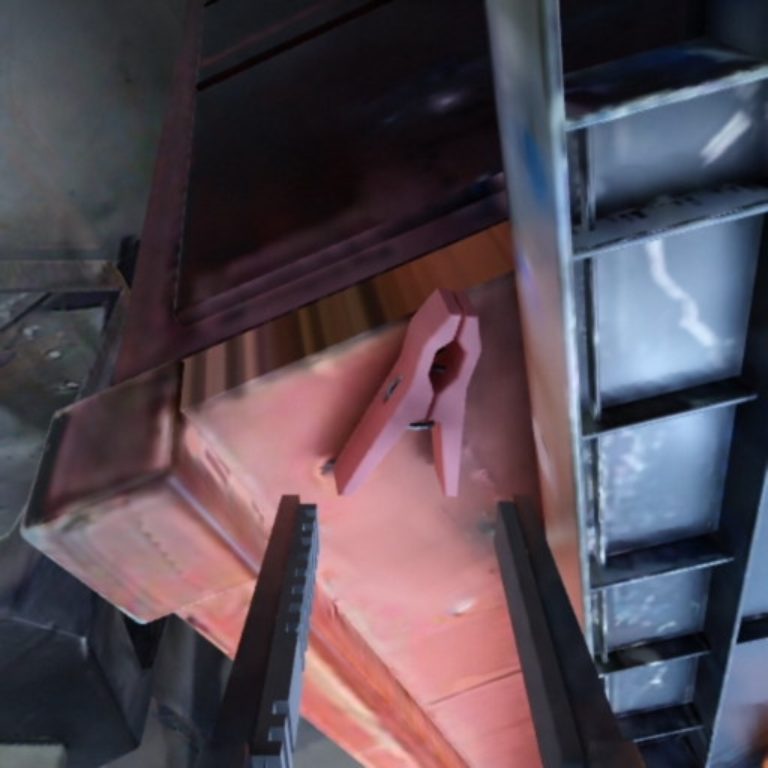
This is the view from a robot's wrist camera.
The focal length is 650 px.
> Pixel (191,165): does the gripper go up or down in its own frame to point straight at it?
In the gripper frame, pointing straight at pixel (191,165) requires the gripper to move up.
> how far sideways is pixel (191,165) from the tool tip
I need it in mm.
Best guess: 75 mm to the left.
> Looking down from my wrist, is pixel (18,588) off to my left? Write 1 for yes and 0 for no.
1
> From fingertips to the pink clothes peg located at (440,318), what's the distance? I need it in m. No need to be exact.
Around 0.04 m, I'd say.
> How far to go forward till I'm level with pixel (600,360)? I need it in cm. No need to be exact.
About 2 cm.
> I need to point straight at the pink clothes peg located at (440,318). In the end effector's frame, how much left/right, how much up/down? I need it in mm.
It's 6 mm to the right and 41 mm up in the gripper's frame.
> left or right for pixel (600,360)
Right, judging by the image.
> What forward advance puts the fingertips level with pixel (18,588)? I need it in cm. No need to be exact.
Around 23 cm forward.
